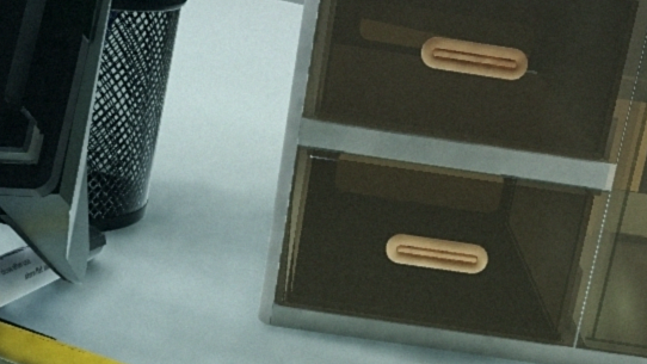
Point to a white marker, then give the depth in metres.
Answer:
(1, 271), 0.419 metres

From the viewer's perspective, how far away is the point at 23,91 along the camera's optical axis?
0.36 metres

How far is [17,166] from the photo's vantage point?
36.0 cm

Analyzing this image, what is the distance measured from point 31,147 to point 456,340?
0.18 metres

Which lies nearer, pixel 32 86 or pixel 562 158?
pixel 32 86

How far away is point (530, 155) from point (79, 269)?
158 millimetres

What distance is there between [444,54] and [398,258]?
0.237 feet

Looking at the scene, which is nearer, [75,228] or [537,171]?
[75,228]

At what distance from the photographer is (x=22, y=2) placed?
362 mm

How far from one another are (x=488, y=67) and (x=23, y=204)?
0.517ft

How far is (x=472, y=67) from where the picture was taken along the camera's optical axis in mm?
431

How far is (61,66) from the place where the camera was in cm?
37.4

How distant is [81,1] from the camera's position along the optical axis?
386 mm

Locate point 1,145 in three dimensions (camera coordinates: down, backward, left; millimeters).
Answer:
(-10, -351, 85)

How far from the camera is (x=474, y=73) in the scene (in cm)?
43.2

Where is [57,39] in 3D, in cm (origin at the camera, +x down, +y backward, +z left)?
(-4.0, -37.6, 7.5)

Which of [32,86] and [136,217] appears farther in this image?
[136,217]

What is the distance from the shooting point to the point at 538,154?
0.45 m
